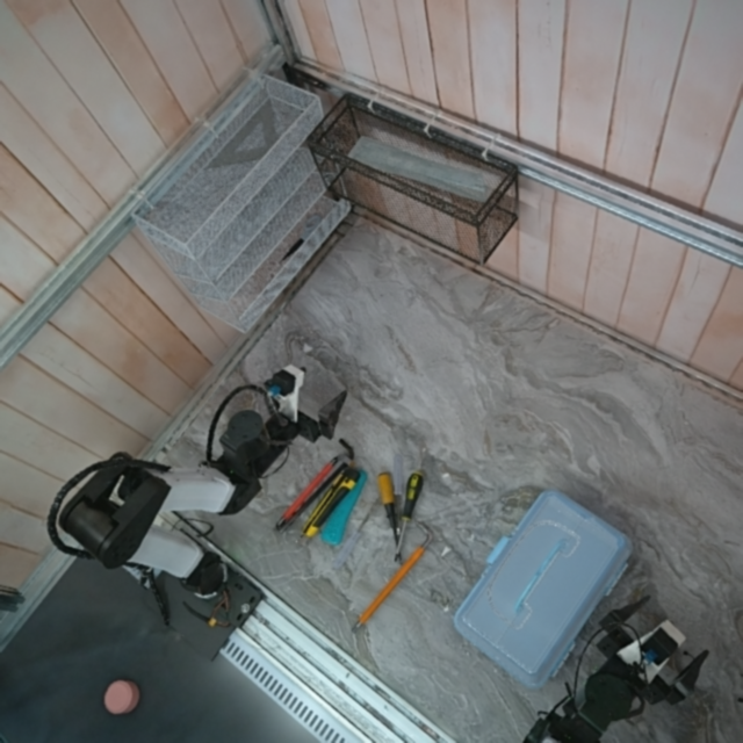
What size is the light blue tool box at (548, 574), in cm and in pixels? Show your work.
Actual size ≈ 26.0 cm
Endpoints: (492, 660), (590, 512)
Size in pixels = √((590 − 492)² + (660 − 512)²) = 178 px
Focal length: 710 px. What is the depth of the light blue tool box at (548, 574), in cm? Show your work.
Distance = focal length × actual size / size in pixels = 710 × 26.0 / 178 = 103.7 cm
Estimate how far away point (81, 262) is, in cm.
105.6
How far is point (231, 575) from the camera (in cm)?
125.2
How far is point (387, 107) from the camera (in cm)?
113.2
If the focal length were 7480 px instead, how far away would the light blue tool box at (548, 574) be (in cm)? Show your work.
Distance = focal length × actual size / size in pixels = 7480 × 26.0 / 178 = 1092.6 cm
